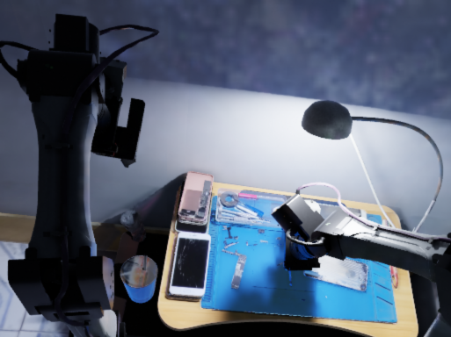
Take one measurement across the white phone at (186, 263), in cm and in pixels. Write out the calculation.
Physical size ≈ 7.7 cm
Edges: (173, 262), (208, 266)
Size in pixels = √((208 - 173)² + (266 - 262)²) = 35 px
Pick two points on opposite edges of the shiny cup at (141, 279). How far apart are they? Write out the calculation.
Physical size ≈ 8.3 cm
Edges: (121, 279), (156, 279)
Size in pixels = 156 - 121 = 35 px
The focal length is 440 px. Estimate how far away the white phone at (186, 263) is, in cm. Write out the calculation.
Depth = focal length × physical size / size in pixels = 440 × 7.7 / 35 = 96.8 cm
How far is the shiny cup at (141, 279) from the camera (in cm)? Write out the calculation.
Depth = focal length × physical size / size in pixels = 440 × 8.3 / 35 = 104.3 cm
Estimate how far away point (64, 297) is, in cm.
51.3
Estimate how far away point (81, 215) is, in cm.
47.9
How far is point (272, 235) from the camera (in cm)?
108.7
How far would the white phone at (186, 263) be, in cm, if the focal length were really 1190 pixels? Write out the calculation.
Depth = focal length × physical size / size in pixels = 1190 × 7.7 / 35 = 261.8 cm
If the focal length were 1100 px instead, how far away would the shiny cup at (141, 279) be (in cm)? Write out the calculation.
Depth = focal length × physical size / size in pixels = 1100 × 8.3 / 35 = 260.9 cm
